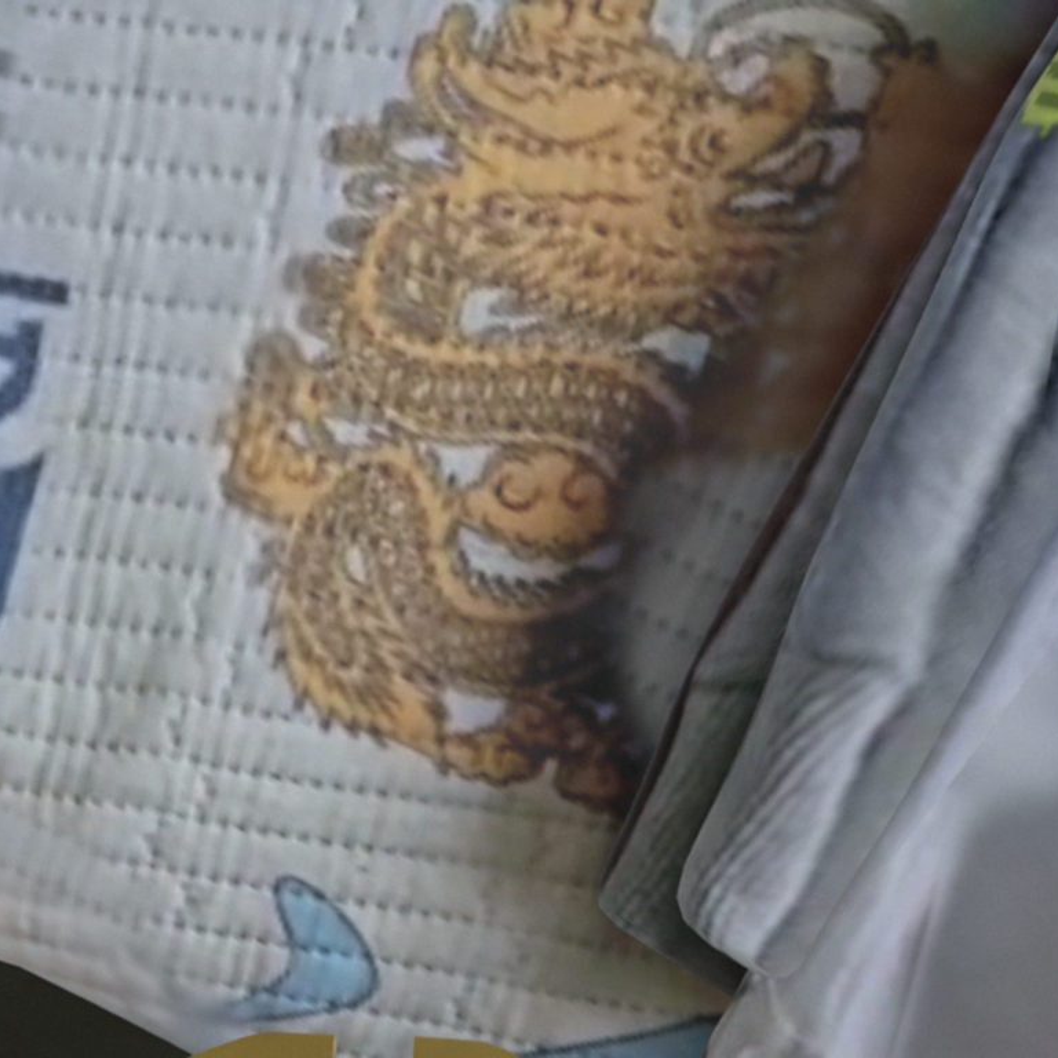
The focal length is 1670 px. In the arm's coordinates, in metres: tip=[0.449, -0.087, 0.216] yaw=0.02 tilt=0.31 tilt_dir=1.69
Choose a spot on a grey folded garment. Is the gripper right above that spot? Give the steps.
Grey folded garment: at (984, 466)
Spot straight below the gripper: (463, 491)
Offset right in the picture ≈ 0.079 m
Offset up in the picture ≈ 0.015 m
Picture right, in the arm's axes = (cos(yaw), sin(yaw)) = (cos(0.02), sin(0.02)) = (1.000, 0.020)
Picture up, in the arm's axes = (-sin(yaw), cos(yaw)) = (-0.020, 1.000)
Move = offset right * picture right + offset up * picture up = 0.079 * (1.000, 0.020) + 0.015 * (-0.020, 1.000) = (0.079, 0.017) m
Goal = tip + move = (0.449, -0.087) + (0.079, 0.017) = (0.528, -0.070) m
Distance to move = sqrt(0.079^2 + 0.017^2) = 0.081 m
Lined up (within 0.02 m)? 0.081 >= 0.02, so no
